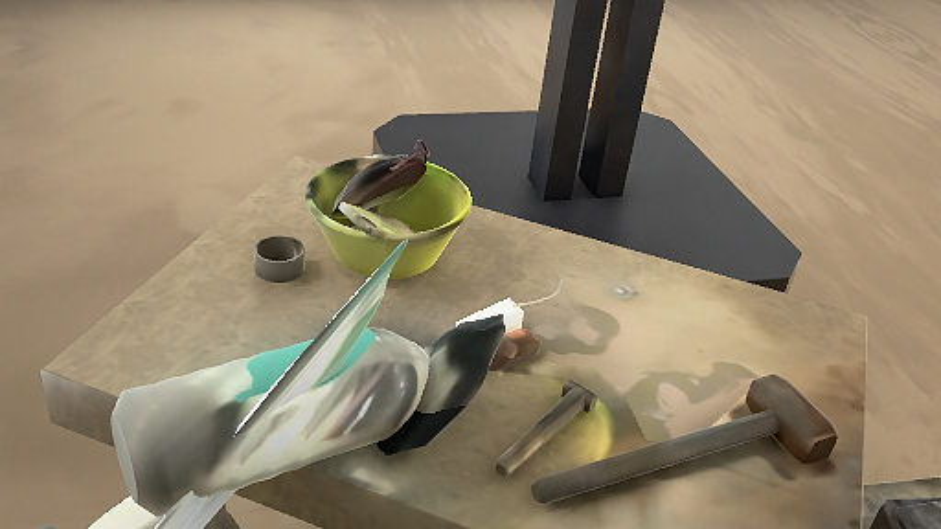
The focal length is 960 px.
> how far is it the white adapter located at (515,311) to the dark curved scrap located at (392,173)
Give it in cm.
about 22.8cm
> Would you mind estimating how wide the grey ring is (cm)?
about 5.5cm
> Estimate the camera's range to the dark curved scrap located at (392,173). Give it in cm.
about 109.4cm
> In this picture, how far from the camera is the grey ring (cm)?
about 105.9cm
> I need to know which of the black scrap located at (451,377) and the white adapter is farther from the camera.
the white adapter
